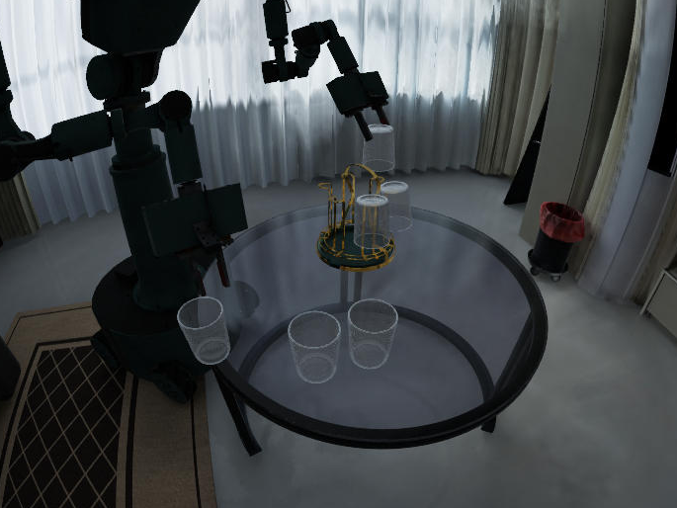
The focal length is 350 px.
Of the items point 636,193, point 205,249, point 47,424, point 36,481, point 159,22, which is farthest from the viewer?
point 636,193

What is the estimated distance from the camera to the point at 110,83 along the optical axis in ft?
1.968

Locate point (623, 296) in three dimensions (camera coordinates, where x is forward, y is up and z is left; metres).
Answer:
(1.301, -0.203, -1.358)

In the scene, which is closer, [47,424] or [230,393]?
[230,393]

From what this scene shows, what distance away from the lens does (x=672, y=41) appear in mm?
720

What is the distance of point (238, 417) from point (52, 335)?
103.9 centimetres

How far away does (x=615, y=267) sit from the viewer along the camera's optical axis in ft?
4.153

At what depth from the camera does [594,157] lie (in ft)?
4.378

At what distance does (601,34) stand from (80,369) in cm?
246.1

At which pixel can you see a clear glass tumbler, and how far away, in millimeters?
(198, 319), 585 millimeters

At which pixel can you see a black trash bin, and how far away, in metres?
(552, 220), 1.334 metres

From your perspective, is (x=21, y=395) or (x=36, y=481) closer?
(x=36, y=481)

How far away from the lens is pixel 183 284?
37.48 inches

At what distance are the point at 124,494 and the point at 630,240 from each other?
2.039m

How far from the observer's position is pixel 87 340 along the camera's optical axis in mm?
1124

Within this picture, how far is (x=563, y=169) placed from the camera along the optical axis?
143.7 centimetres

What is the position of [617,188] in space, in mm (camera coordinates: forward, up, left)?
(1158, 282, -1179)

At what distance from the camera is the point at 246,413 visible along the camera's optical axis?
929mm

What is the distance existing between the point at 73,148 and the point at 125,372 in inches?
35.83
